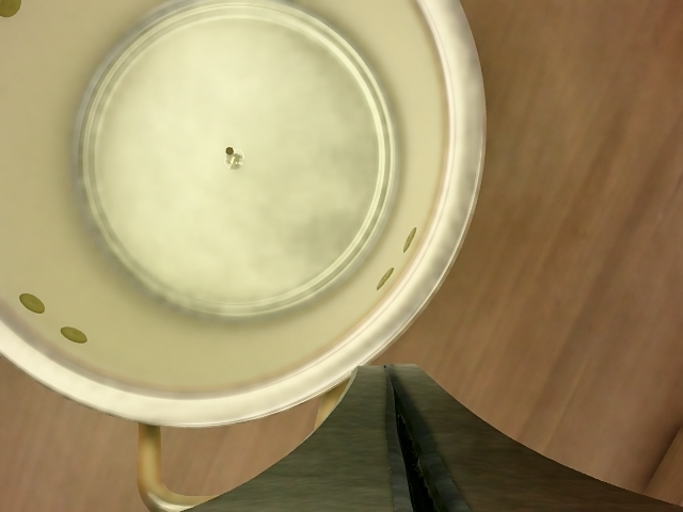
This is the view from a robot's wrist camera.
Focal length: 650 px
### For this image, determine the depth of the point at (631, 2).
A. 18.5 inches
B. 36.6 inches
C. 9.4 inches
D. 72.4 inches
C.

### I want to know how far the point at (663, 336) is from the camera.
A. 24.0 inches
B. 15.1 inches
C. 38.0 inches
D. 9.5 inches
D.

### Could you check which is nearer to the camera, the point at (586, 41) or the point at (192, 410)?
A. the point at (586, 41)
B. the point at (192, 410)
B.

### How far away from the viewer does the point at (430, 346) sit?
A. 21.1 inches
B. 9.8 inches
B.

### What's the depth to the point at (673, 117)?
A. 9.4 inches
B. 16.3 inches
A.

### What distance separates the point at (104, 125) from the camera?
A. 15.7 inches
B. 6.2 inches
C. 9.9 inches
C.

